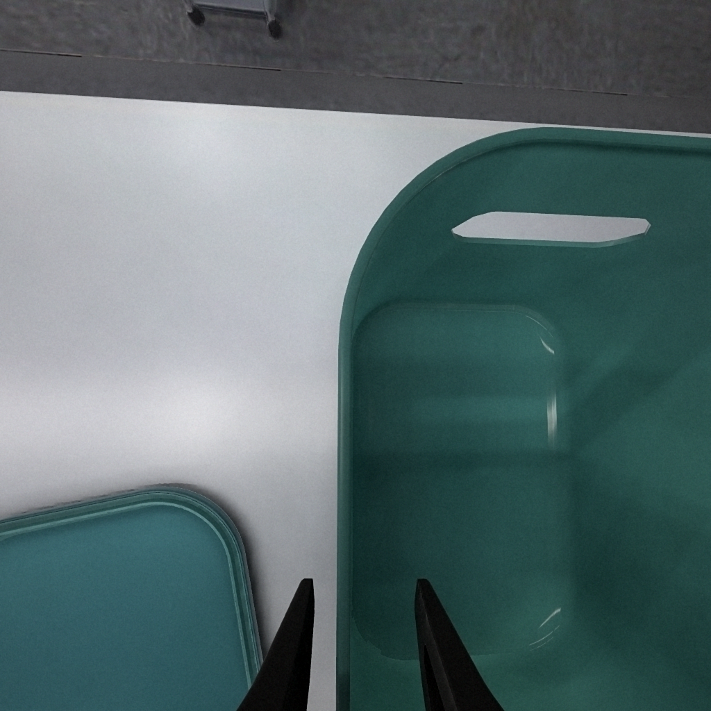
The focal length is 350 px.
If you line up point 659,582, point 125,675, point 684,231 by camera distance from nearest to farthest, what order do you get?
1. point 684,231
2. point 659,582
3. point 125,675

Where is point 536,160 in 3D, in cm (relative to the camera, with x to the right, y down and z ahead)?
(5.0, -5.4, 9.6)

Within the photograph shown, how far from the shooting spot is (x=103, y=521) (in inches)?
8.10

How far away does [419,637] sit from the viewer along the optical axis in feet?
0.329

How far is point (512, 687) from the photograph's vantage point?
0.650 ft

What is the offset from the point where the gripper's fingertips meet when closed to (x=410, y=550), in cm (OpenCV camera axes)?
(3.2, 5.2, 11.4)

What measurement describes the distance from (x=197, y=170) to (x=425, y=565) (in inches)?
11.60

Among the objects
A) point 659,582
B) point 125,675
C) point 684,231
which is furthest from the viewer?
point 125,675

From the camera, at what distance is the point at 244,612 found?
20.5 centimetres

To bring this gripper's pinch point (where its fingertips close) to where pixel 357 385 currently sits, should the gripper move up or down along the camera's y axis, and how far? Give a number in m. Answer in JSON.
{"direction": "up", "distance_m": 0.054}

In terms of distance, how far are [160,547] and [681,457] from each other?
0.918 feet

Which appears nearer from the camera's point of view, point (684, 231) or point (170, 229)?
point (684, 231)

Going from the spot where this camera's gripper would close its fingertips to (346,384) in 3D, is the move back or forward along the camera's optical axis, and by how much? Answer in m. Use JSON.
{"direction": "back", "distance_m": 0.029}

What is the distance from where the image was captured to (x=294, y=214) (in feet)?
0.753

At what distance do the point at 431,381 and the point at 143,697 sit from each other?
25.3 centimetres

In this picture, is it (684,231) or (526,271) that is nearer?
(684,231)

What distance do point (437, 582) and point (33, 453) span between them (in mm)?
259

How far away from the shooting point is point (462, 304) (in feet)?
0.750

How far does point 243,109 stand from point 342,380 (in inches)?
9.45

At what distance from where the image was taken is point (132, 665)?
202 millimetres

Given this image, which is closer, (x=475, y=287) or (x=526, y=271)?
(x=526, y=271)

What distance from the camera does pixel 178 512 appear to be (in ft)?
0.689

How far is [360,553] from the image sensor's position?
21.6cm

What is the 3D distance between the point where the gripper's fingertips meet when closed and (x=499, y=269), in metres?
0.151

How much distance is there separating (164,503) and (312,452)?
0.089 meters

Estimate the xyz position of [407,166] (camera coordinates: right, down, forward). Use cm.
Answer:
(3.6, -13.1, 23.9)

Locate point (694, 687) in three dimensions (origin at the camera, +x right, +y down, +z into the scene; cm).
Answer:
(15.0, 14.7, 15.3)
